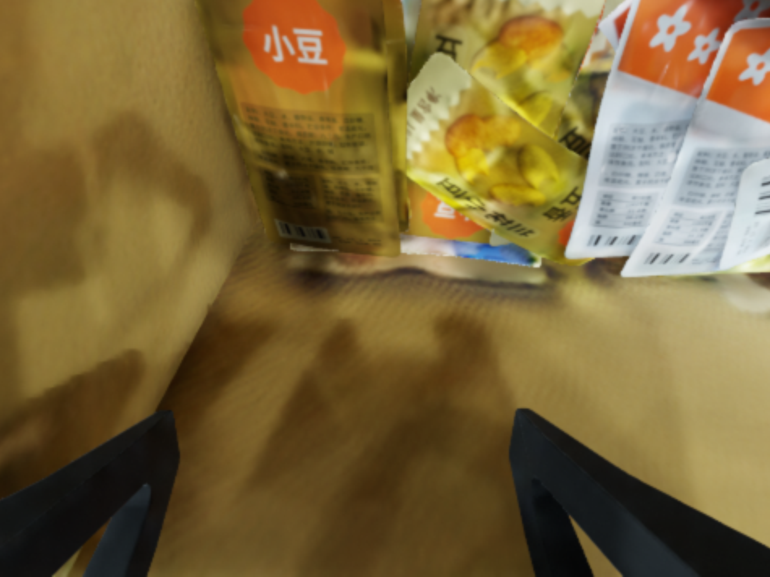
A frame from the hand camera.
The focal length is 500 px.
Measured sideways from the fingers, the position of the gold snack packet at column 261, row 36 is 3.0 cm to the left.
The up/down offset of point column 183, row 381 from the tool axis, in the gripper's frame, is 2.4 cm down.
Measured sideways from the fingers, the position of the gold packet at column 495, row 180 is 5.9 cm to the right.
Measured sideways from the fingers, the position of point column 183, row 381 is 5.7 cm to the left.
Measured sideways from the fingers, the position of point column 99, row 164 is 6.0 cm to the left.
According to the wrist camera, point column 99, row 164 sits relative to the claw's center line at 5.2 cm up.
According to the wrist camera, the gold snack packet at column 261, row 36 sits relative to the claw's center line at 8.2 cm up.
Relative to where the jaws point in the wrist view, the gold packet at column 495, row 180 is 2.7 cm up.
